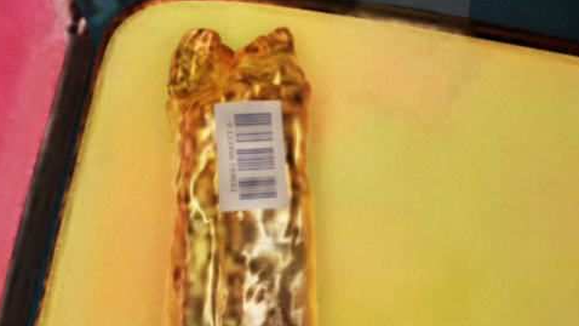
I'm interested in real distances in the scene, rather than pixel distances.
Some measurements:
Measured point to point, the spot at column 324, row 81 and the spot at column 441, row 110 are 54 mm apart.
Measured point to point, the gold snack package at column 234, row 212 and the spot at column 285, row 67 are 60 mm apart.
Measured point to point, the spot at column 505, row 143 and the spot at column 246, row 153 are 123 mm apart.
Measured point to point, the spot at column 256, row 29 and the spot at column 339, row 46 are 40 mm apart.
